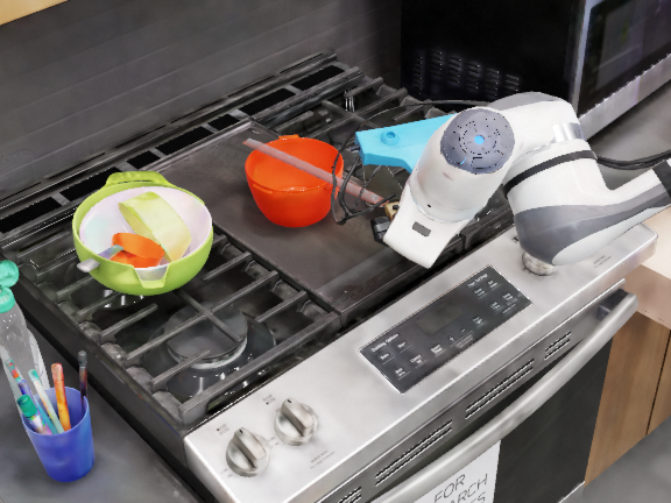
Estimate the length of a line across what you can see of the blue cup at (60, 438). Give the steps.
Physical size ~ 7.2 cm
Edges: (36, 450), (90, 424)
Size in pixels = sqrt((90 - 36)**2 + (450 - 424)**2) = 60 px
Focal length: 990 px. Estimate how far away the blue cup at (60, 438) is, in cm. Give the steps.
Distance = focal length * physical size / size in pixels = 990 * 7.2 / 60 = 118.8 cm
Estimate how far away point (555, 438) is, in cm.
161.5
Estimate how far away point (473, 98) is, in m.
1.734
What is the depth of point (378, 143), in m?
1.164
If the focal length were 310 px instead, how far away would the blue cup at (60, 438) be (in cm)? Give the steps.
Distance = focal length * physical size / size in pixels = 310 * 7.2 / 60 = 37.2 cm
